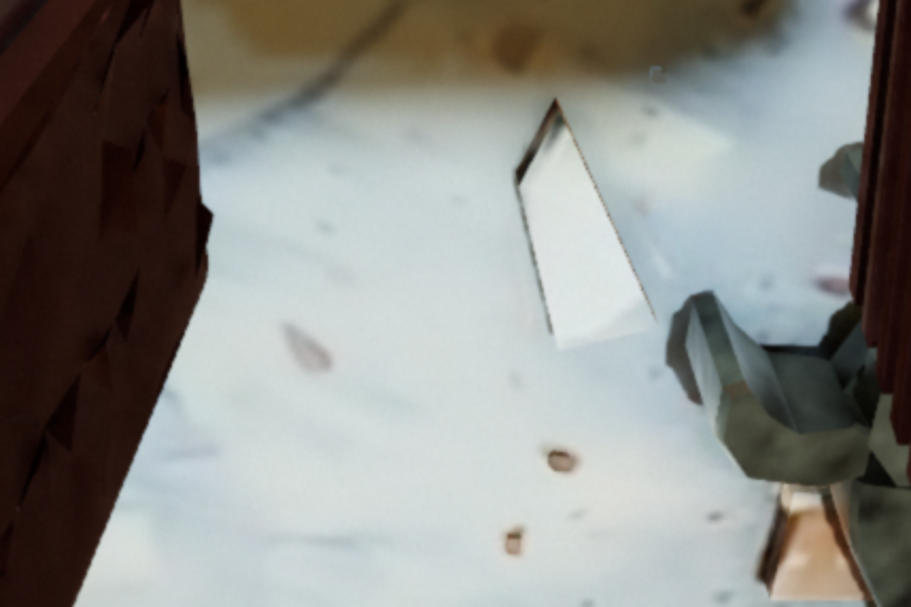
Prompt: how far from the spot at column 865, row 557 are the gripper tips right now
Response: roughly 15.8 cm

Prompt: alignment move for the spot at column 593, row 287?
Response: right: 0.5 cm and down: 7.7 cm

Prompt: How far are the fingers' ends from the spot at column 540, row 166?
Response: roughly 12.0 cm

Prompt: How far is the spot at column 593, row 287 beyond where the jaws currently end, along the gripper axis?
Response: roughly 10.7 cm

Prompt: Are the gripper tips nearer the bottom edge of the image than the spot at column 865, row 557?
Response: no

